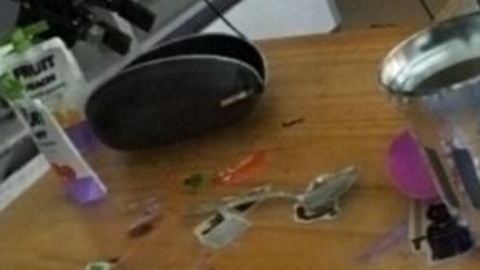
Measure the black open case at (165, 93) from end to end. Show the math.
Actual size: about 16.6 cm
Edges: (85, 117), (266, 65)
Apparent size = sqrt((266 - 85)^2 + (117 - 65)^2) = 188 px
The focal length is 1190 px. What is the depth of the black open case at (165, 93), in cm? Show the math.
Distance = focal length * actual size / apparent size = 1190 * 16.6 / 188 = 105.1 cm
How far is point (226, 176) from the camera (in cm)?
95.5
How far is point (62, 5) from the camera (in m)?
1.149
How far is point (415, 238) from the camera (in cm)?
76.6
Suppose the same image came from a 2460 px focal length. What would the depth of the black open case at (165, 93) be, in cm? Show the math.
Distance = focal length * actual size / apparent size = 2460 * 16.6 / 188 = 217.2 cm
